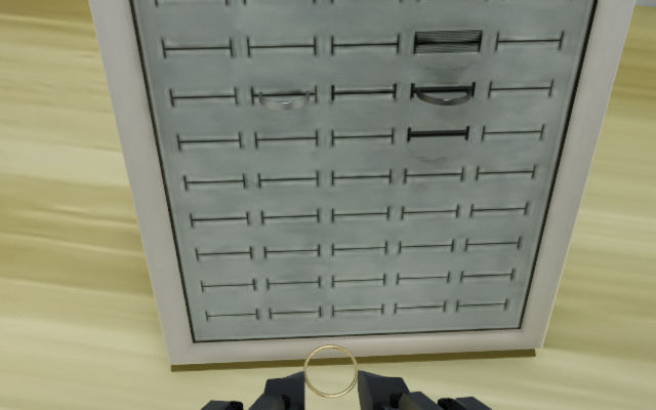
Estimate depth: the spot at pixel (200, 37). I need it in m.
0.212 meters
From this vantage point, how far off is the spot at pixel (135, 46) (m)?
0.211 meters
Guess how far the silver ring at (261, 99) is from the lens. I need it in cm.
21.9 centimeters
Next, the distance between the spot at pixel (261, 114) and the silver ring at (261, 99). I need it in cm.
1.1 centimeters
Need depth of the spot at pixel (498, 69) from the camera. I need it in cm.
22.5 centimeters
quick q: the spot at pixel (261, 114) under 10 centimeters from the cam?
no
